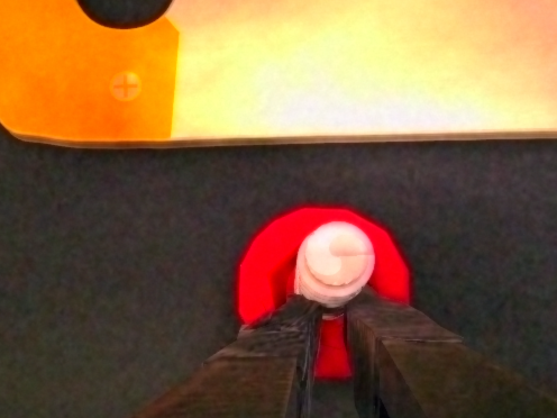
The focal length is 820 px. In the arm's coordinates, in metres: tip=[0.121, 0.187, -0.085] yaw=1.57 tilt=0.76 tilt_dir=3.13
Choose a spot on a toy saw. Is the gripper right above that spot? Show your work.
Toy saw: at (533, 30)
Where the gripper would land: (325, 321)
Error right in the image ≈ 0.047 m
Error up in the image ≈ 0.063 m
Image right, in the arm's axes = (cos(yaw), sin(yaw)) = (cos(1.57), sin(1.57)) = (0.001, 1.000)
Image up, in the arm's axes = (-sin(yaw), cos(yaw)) = (-1.000, 0.001)
Move = error right × image right + error up × image up = 0.047 × (0.001, 1.000) + 0.063 × (-1.000, 0.001) = (-0.063, 0.047) m
Goal = tip + move = (0.121, 0.187) + (-0.063, 0.047) = (0.058, 0.234) m
Length of the move = √((-0.063)² + 0.047²) = 0.079 m
Lined up (within 0.02 m)? 0.079 ≥ 0.02, so no
